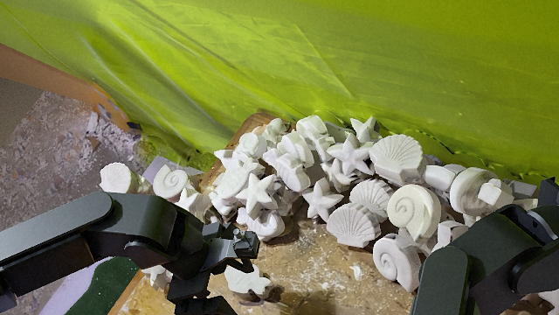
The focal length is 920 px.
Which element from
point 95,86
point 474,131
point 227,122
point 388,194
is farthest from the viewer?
point 95,86

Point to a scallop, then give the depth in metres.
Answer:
(397, 160), 1.199 metres

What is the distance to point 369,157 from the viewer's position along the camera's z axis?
1.267 m

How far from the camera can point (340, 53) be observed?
44.57 inches

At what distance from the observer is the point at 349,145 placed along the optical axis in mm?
1247

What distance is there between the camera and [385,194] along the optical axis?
4.065ft

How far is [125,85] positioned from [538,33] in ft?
3.691

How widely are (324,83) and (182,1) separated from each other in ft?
0.742

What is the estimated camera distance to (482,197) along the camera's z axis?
3.662ft

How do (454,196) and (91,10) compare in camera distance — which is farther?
(91,10)

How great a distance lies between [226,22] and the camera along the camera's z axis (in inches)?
49.16

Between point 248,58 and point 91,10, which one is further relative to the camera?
point 91,10

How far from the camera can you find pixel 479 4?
2.770 feet

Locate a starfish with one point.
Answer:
(257, 201)

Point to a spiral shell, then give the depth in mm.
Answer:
(411,209), 1188 mm

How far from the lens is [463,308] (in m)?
0.783

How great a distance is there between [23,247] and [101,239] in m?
0.091

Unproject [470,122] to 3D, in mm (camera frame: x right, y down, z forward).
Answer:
(234, -42, 1122)

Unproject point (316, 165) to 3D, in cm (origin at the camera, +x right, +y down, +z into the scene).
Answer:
(5.5, 1.2, 135.5)

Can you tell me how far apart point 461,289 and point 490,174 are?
1.274 feet
